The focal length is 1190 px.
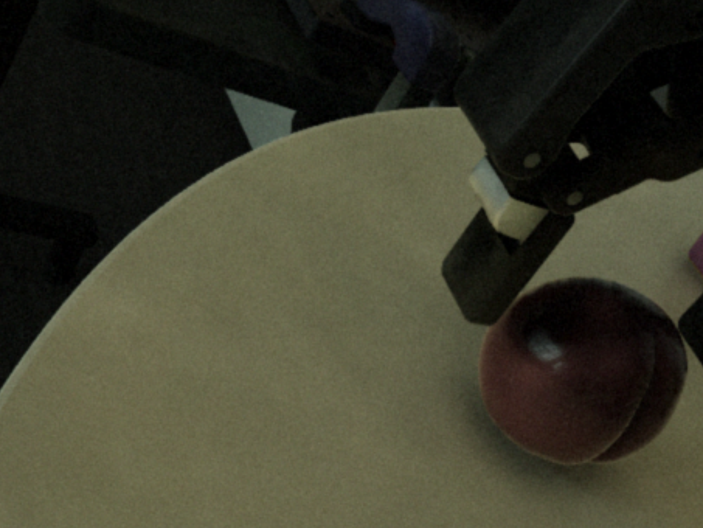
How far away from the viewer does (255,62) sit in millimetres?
605

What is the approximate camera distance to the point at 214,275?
12.37 inches

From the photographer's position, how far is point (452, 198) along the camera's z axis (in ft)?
1.401

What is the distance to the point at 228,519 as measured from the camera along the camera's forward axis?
0.815 ft

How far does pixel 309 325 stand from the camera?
1.045ft

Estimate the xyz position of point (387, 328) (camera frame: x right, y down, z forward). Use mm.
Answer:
(10, 18, 337)

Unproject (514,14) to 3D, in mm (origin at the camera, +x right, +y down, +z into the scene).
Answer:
(35, -54, 257)

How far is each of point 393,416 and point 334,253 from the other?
66mm

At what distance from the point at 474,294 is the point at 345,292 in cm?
5.9

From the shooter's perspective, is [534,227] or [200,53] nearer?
[534,227]

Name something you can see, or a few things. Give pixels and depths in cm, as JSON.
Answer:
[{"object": "dark purple plum", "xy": [571, 337], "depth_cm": 29.8}]

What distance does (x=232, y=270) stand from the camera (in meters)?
0.320

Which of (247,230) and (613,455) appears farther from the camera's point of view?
(247,230)

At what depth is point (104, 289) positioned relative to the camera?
0.941ft

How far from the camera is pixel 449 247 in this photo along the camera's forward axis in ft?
1.298

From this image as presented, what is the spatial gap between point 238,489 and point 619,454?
112 millimetres

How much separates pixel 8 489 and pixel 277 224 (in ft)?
0.464

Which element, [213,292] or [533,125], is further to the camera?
[213,292]
